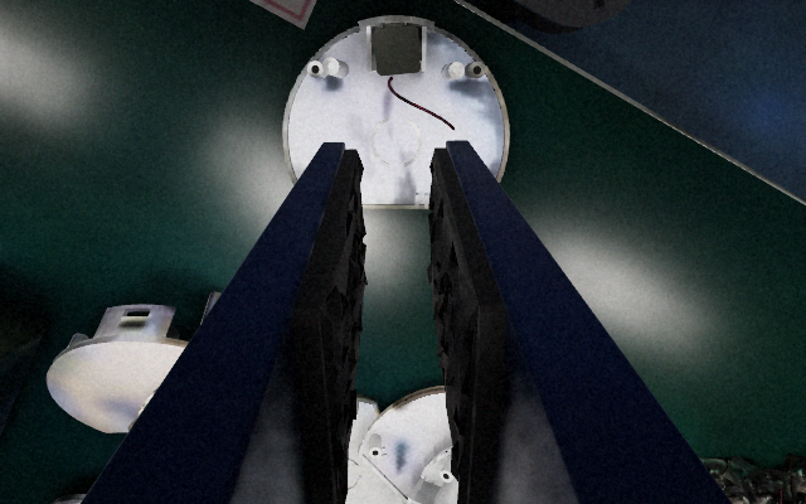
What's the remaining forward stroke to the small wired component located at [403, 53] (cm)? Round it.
10
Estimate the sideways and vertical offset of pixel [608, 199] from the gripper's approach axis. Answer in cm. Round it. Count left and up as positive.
(-8, -4)
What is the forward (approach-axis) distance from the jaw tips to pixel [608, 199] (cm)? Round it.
11
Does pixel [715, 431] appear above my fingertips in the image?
No.
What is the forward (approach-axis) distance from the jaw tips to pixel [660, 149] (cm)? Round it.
11
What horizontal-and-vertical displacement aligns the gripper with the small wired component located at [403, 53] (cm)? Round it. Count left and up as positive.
(0, 2)
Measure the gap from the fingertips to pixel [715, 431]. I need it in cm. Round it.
23
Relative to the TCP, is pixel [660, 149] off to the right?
Yes.
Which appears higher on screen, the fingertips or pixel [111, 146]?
Pixel [111, 146].
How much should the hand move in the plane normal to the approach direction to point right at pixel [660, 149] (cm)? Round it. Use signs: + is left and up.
(-10, -2)
